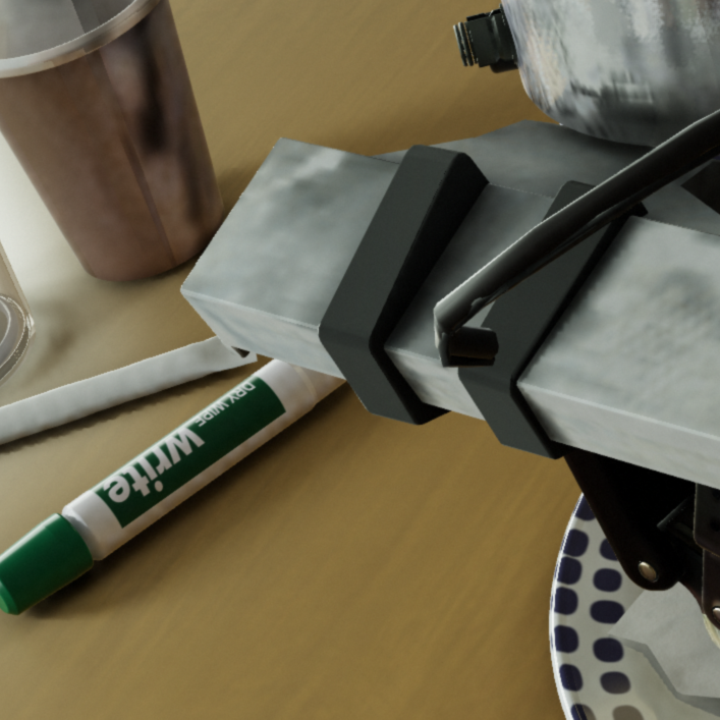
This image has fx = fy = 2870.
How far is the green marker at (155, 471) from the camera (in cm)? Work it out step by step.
Real span: about 1.8 cm
Opposite edges: (142, 452), (179, 503)
Apparent span = sqrt((179 - 142)^2 + (503 - 452)^2) = 63 px
Depth = focal length * real span / apparent span = 2870 * 1.8 / 63 = 82.0 cm
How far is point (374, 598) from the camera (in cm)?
74.2
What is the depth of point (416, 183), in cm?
49.3
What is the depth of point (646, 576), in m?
0.618
